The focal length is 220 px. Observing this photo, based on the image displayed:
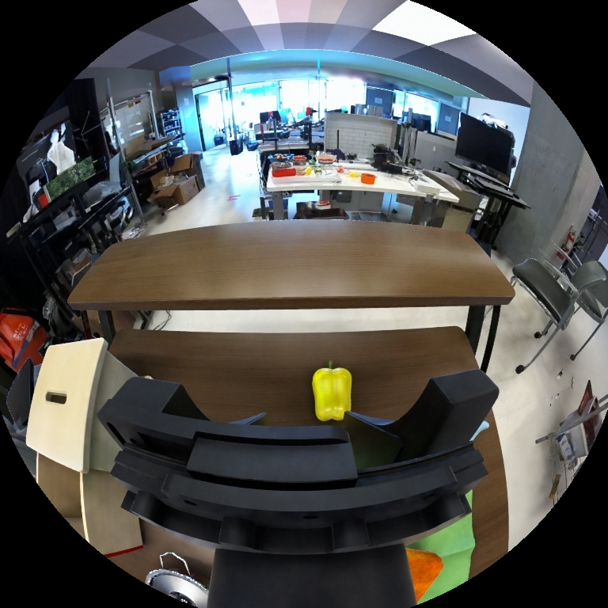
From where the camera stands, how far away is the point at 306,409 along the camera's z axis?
0.798 ft

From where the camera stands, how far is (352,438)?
0.12 m

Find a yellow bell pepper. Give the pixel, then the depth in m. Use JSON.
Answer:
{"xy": [329, 391], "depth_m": 0.219}

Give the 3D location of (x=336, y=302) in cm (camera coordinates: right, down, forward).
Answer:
(2.8, -0.1, 19.2)

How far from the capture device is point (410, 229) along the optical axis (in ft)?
0.90

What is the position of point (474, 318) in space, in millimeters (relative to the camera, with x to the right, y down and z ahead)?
(281, 24, 289)

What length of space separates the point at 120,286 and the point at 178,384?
25.4cm

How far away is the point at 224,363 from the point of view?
0.931ft

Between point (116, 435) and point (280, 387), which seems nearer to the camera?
point (116, 435)

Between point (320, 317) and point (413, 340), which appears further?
point (320, 317)

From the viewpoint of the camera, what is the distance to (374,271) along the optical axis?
0.690 feet

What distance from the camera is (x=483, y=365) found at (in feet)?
0.83

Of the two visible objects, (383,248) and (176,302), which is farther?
(383,248)

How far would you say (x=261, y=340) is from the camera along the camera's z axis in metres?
0.31

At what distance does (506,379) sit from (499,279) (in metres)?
1.27

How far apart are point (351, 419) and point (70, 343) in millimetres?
326

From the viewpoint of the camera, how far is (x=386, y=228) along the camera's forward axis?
0.896 feet

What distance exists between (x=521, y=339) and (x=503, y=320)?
211 mm
